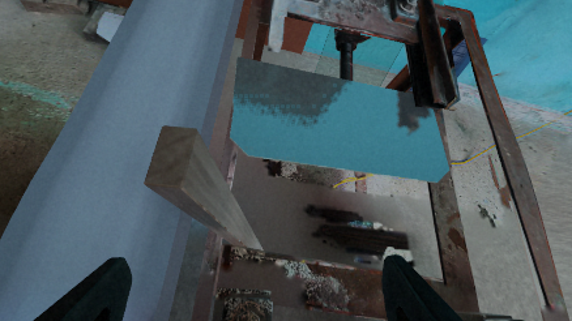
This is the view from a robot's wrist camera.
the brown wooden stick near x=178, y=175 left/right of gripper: Left.
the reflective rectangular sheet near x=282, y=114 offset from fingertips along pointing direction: 0.32 metres.
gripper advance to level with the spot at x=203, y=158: 0.07 metres.
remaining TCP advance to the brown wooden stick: 0.05 metres.
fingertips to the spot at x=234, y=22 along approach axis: 0.41 metres.
